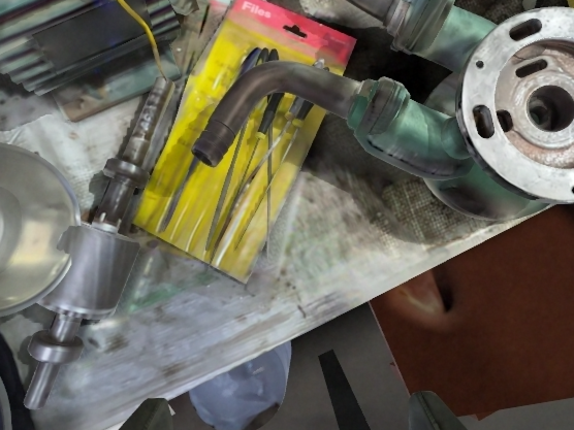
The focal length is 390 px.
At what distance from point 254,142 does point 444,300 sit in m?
0.436

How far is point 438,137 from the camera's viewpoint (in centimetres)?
25.0

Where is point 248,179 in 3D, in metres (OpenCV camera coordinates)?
(-0.029, -0.026, 0.292)

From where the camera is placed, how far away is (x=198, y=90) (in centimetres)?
30.8

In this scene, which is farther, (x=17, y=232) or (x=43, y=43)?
(x=17, y=232)

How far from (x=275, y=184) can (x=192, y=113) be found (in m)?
0.085

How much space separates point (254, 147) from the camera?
0.295 m

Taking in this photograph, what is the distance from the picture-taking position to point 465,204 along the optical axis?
0.944 feet

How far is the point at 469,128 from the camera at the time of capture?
23.2 cm

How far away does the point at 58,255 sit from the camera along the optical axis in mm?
259

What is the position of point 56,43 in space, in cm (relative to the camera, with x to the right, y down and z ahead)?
(-13.8, -10.2, 23.4)

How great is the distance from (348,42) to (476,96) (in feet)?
0.383

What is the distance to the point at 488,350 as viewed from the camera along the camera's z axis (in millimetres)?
585

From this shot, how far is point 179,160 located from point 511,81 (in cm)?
23.2

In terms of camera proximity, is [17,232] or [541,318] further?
[541,318]

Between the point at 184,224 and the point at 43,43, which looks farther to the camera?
the point at 184,224

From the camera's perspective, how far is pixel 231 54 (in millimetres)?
310

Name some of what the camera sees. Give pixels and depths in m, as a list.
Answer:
- green pump housing (532,99): 0.256 m
- steel motor rotor (96,285): 0.264 m
